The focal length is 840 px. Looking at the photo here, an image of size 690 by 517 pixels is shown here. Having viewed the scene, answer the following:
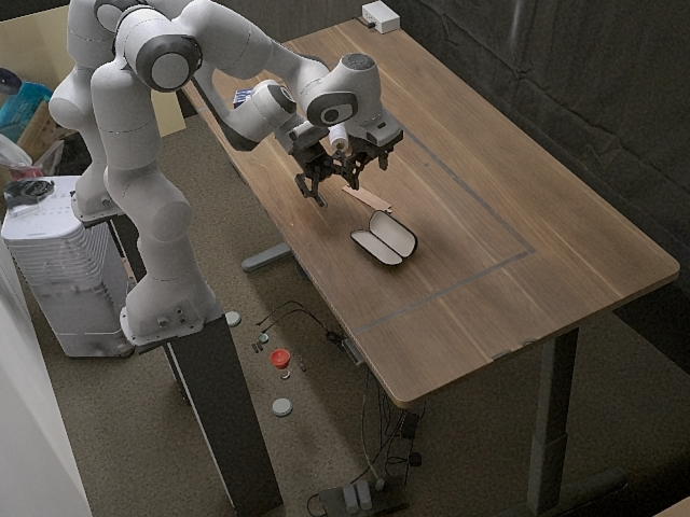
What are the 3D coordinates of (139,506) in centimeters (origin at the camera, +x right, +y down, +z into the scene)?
(-63.5, 76.8, 259.1)

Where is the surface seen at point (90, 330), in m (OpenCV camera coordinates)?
(-0.888, 0.250, 2.921)

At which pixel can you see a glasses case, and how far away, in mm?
(402, 238), 2026 mm

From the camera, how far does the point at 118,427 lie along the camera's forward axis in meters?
2.817

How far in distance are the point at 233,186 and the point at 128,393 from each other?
112.7 centimetres

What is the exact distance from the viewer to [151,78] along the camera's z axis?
147.3cm

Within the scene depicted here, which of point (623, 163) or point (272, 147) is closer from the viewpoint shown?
point (623, 163)

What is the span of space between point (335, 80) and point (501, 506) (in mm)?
1400

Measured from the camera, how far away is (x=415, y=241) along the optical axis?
6.448 feet

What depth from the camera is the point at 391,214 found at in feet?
6.955

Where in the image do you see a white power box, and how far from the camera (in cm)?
[381, 18], 274.5 cm

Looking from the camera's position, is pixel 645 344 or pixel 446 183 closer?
pixel 446 183

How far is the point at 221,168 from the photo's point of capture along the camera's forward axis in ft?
12.413

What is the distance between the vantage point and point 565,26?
2.174 metres

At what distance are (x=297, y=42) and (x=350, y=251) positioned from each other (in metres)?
1.039

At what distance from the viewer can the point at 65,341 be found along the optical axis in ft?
9.755

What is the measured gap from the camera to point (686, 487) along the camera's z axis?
2.443 metres

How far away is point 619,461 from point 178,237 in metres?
1.575

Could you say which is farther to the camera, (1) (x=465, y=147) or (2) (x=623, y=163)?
(1) (x=465, y=147)
